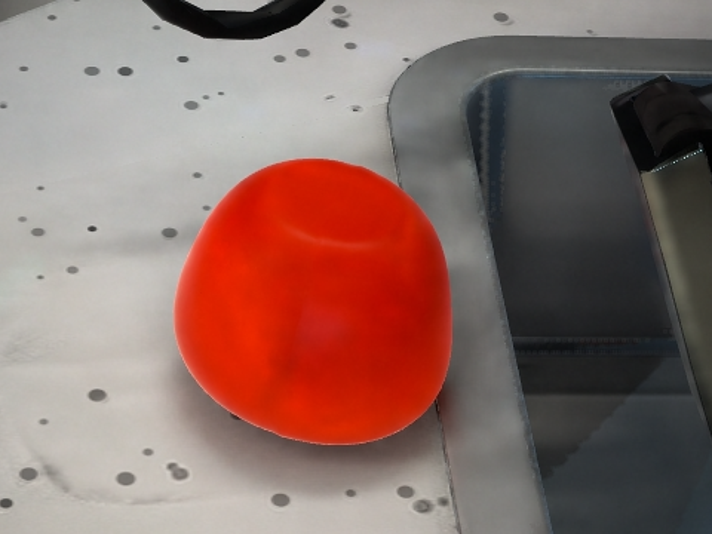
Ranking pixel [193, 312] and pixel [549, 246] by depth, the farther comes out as pixel [549, 246].
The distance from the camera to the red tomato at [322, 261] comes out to 40.6 cm.
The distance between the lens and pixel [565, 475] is 52.1 cm.
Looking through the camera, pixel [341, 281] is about 40.6 cm away.
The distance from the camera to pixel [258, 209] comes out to 41.3 cm.
